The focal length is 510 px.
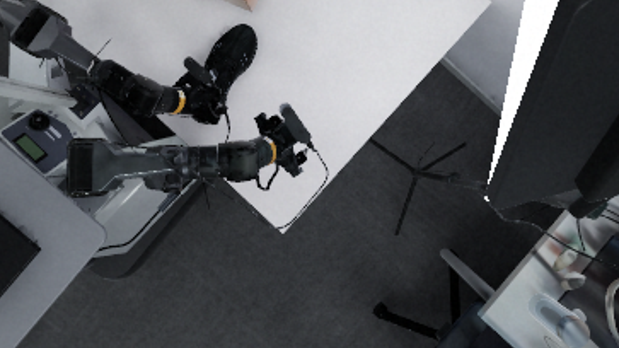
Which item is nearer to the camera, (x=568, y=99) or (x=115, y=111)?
(x=568, y=99)

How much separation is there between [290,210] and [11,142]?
0.696 metres

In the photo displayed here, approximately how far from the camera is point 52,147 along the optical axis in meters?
1.316

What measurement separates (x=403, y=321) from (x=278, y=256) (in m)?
0.530

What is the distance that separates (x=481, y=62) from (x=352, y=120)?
695mm

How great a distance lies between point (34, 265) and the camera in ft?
4.209

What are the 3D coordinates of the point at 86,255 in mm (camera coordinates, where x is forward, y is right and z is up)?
(1278, -520, -180)

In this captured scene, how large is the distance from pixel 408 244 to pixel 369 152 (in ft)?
1.293

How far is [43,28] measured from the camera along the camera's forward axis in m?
1.000

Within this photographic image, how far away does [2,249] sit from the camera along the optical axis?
1.263 m

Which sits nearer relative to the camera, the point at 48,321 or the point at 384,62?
the point at 384,62

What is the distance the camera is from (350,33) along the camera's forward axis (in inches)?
50.42

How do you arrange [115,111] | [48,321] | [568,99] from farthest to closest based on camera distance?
[48,321]
[115,111]
[568,99]

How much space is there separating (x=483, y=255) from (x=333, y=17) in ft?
4.061

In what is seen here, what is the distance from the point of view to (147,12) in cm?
129.2

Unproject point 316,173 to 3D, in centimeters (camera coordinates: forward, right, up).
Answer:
(131.0, 2.1, 0.9)

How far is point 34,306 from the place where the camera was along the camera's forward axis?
1290mm

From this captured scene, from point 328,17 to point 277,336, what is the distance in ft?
4.359

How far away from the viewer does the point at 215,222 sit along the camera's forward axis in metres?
2.088

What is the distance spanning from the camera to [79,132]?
1.356 m

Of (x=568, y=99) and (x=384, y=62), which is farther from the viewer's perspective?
(x=384, y=62)

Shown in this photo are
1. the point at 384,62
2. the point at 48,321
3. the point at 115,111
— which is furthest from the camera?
the point at 48,321

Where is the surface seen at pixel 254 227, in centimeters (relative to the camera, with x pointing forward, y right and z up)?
(208.5, -20.7, -19.8)
